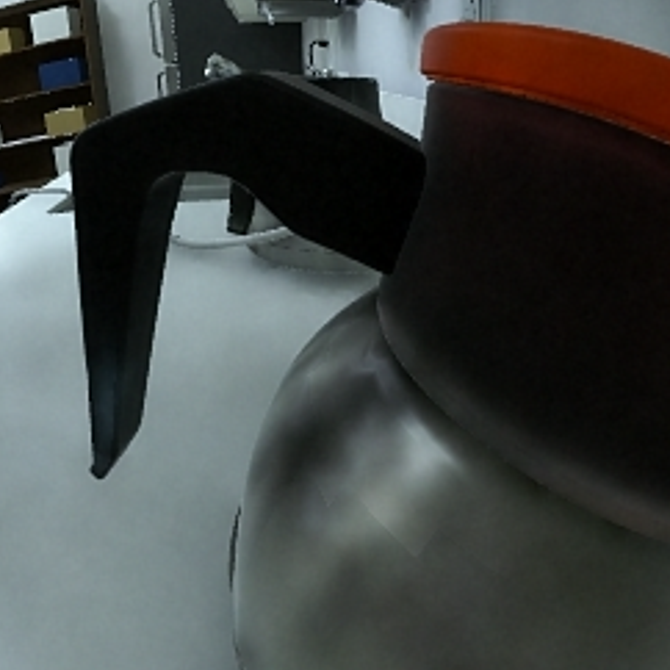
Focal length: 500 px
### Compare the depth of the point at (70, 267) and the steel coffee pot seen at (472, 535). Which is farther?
point at (70, 267)

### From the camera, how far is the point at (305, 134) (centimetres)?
8.5

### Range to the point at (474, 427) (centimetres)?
7.2

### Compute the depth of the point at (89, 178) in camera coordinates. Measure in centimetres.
9.5

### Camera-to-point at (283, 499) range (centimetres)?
9.0

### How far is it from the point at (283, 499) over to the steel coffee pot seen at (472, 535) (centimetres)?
3.8

